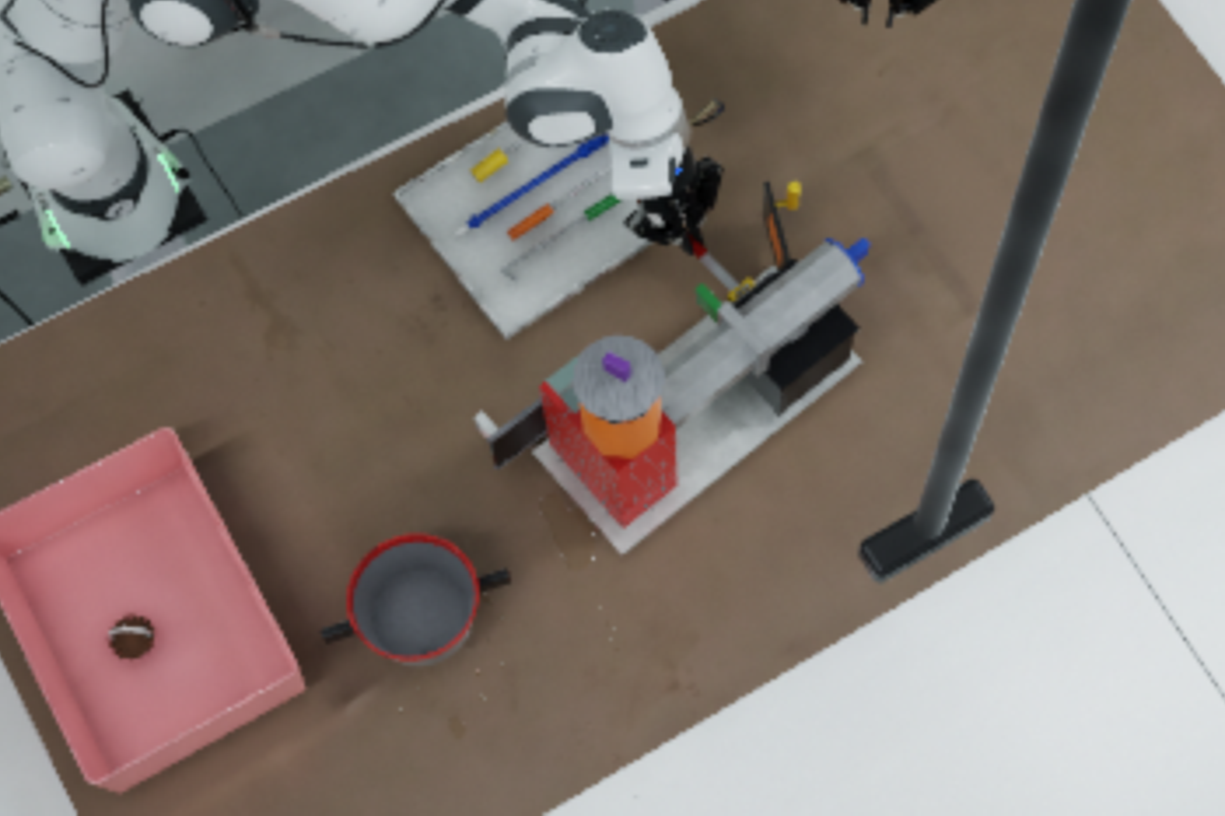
For my lab report, what is the width of the lid @ (617,393), in m? Tell me briefly.
Answer: The physical width of the lid @ (617,393) comes out to 0.09 m.
Tell me the distance between the pink box @ (134,527) and the bucket @ (414,593). Answer in m. Tell me briefly.
Answer: Taking depth into account, the pink box @ (134,527) and the bucket @ (414,593) are 0.32 m apart.
